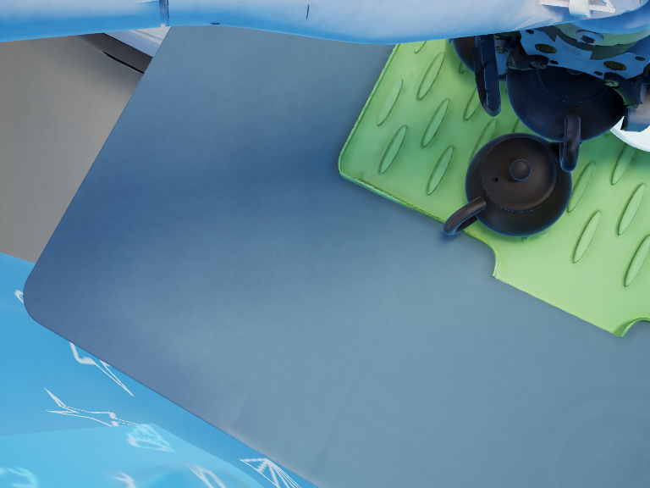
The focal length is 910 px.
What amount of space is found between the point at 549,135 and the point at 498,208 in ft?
0.25

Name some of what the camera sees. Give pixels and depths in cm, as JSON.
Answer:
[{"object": "dark teapot", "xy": [585, 120], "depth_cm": 58.0}]

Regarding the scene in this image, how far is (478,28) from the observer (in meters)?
0.35

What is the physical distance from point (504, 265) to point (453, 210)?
57 mm

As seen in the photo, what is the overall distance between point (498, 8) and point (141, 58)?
995 mm

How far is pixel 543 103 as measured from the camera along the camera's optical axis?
1.909 feet

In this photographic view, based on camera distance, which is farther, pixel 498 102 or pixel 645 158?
pixel 645 158

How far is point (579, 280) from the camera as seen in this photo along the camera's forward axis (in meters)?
0.68

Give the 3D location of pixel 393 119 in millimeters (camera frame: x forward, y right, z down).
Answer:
(723, 55, -98)

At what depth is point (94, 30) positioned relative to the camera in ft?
1.06

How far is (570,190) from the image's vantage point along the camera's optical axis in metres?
0.66

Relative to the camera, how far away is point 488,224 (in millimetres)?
667

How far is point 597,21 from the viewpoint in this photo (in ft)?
1.37

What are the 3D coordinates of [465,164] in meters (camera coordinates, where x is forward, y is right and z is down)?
(0.708, 0.109, -0.061)

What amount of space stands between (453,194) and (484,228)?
0.04m

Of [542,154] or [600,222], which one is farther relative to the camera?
[600,222]

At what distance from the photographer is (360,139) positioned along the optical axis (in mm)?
724

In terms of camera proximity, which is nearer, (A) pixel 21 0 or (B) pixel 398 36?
(A) pixel 21 0
